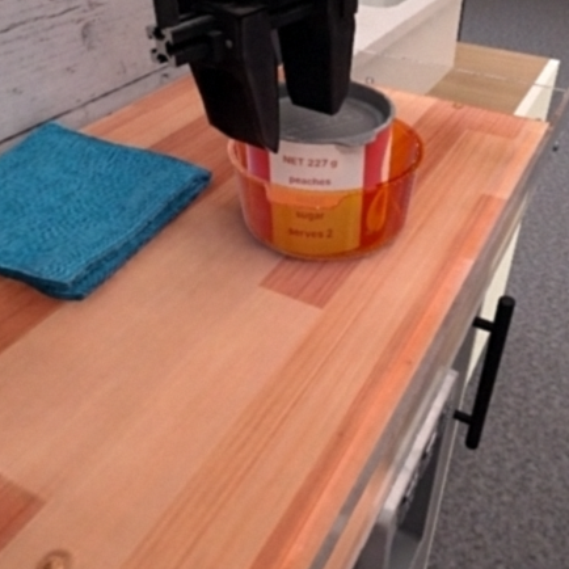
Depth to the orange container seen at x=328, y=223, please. Roughly 9.9 inches.
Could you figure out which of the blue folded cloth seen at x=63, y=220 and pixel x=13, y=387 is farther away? The blue folded cloth seen at x=63, y=220 lies farther out.
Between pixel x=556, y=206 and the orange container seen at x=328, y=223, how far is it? Roughly 50.2 inches.
